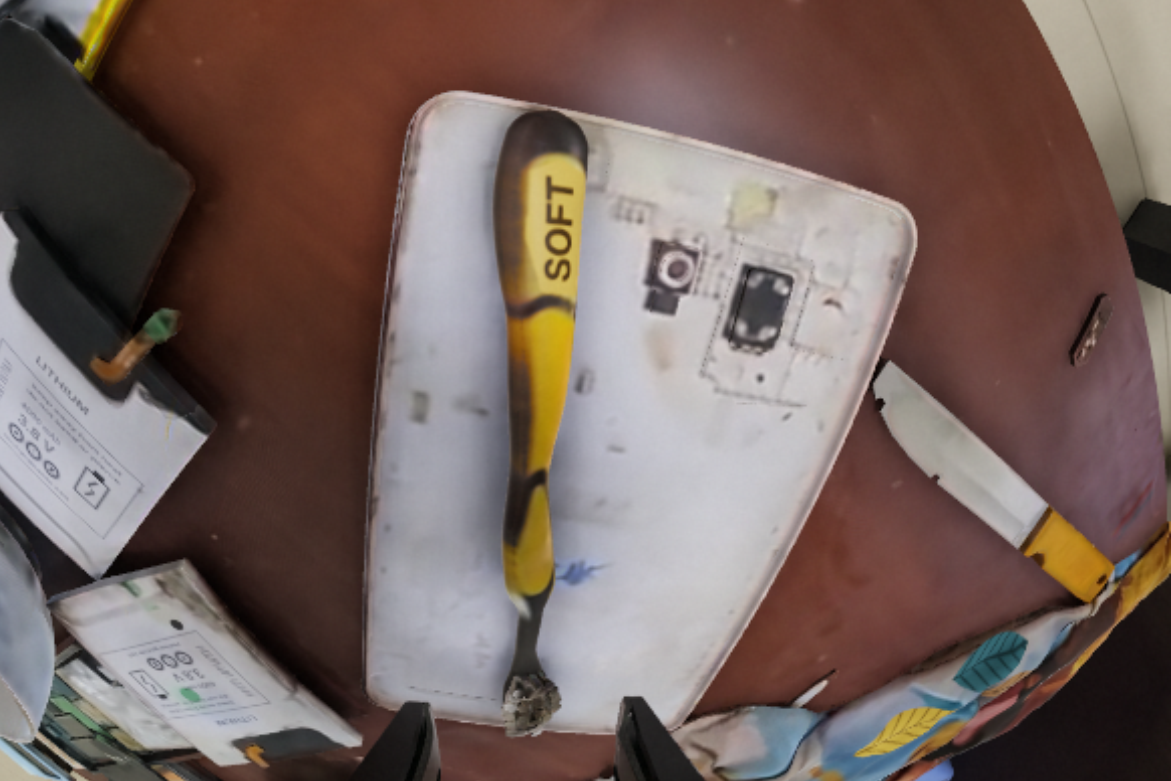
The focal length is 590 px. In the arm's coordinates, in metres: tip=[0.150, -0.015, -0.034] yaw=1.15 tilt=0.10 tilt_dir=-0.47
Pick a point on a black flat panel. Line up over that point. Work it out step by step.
Black flat panel: at (97, 192)
Spot straight below the gripper: (530, 573)
Gap right in the image ≈ -0.092 m
Gap up in the image ≈ 0.087 m
Image right, in the arm's axes = (cos(yaw), sin(yaw)) = (cos(1.15), sin(1.15)) = (0.408, 0.913)
Image up, in the arm's axes = (-sin(yaw), cos(yaw)) = (-0.913, 0.408)
Move = gap right × image right + gap up × image up = -0.092 × (0.408, 0.913) + 0.087 × (-0.913, 0.408) = (-0.117, -0.049) m
Goal = tip + move = (0.150, -0.015) + (-0.117, -0.049) = (0.033, -0.064) m
Length of the move = √((-0.117)² + (-0.049)²) = 0.127 m
Lined up already (within 0.02 m)? 0.127 ≥ 0.02, so no
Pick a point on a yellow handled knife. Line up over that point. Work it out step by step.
Yellow handled knife: at (934, 451)
Spot straight below the gripper: (530, 573)
Gap right in the image ≈ 0.106 m
Gap up in the image ≈ 0.021 m
Image right, in the arm's axes = (cos(yaw), sin(yaw)) = (cos(1.15), sin(1.15)) = (0.408, 0.913)
Image up, in the arm's axes = (-sin(yaw), cos(yaw)) = (-0.913, 0.408)
Move = gap right × image right + gap up × image up = 0.106 × (0.408, 0.913) + 0.021 × (-0.913, 0.408) = (0.024, 0.105) m
Goal = tip + move = (0.150, -0.015) + (0.024, 0.105) = (0.174, 0.090) m
Length of the move = √(0.024² + 0.105²) = 0.108 m
Lined up already (within 0.02 m)? 0.108 ≥ 0.02, so no
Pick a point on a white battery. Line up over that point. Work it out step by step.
White battery: at (139, 627)
Spot straight below the gripper: (530, 573)
Gap right in the image ≈ -0.118 m
Gap up in the image ≈ -0.039 m
Image right, in the arm's axes = (cos(yaw), sin(yaw)) = (cos(1.15), sin(1.15)) = (0.408, 0.913)
Image up, in the arm's axes = (-sin(yaw), cos(yaw)) = (-0.913, 0.408)
Move = gap right × image right + gap up × image up = -0.118 × (0.408, 0.913) + (-0.039) × (-0.913, 0.408) = (-0.013, -0.124) m
Goal = tip + move = (0.150, -0.015) + (-0.013, -0.124) = (0.137, -0.139) m
Length of the move = √((-0.013)² + (-0.124)²) = 0.125 m
Lined up already (within 0.02 m)? 0.125 ≥ 0.02, so no
